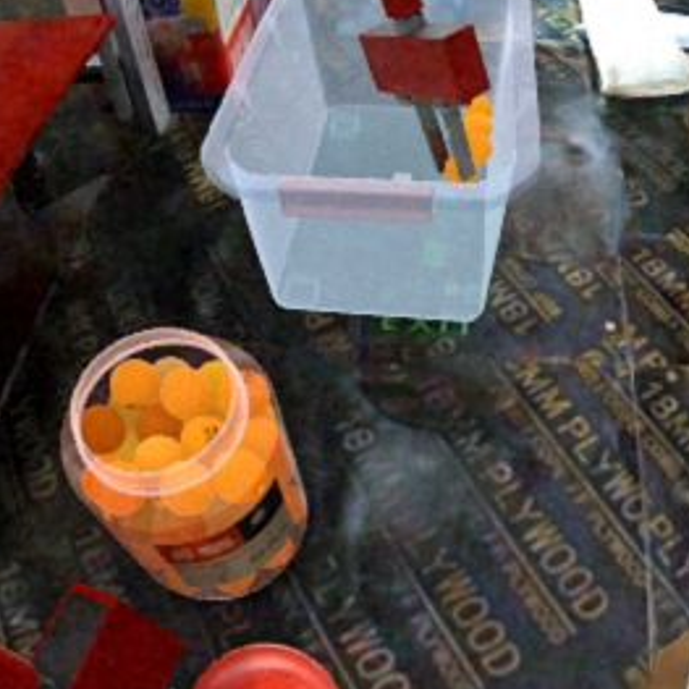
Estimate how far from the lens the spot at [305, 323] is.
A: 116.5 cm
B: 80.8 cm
B: 80.8 cm
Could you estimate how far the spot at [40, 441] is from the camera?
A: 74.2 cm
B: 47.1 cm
A: 74.2 cm
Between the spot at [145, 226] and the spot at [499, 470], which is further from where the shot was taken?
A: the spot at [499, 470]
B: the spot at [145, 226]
B: the spot at [145, 226]
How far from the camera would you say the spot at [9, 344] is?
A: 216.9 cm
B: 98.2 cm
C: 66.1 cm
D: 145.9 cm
C: 66.1 cm
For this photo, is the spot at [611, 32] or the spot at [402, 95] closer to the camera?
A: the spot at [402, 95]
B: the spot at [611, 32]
A: the spot at [402, 95]
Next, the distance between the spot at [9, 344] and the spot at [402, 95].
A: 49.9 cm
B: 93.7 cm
A: 49.9 cm
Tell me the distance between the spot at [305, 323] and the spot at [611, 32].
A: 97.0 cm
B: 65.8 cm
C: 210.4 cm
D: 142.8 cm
B: 65.8 cm
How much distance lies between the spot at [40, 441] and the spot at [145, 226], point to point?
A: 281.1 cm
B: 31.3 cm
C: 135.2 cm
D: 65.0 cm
B: 31.3 cm
